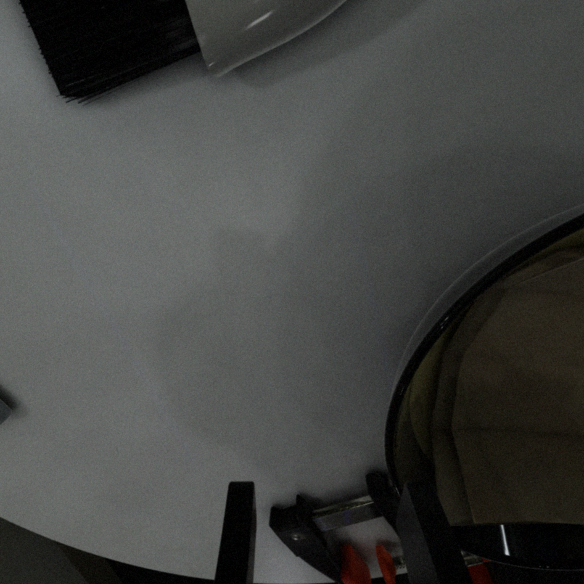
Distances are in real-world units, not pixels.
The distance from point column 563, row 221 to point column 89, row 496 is 0.337 m.
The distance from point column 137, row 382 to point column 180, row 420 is 0.039 m.
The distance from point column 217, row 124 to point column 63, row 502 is 0.305 m.
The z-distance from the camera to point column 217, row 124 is 0.144 m.
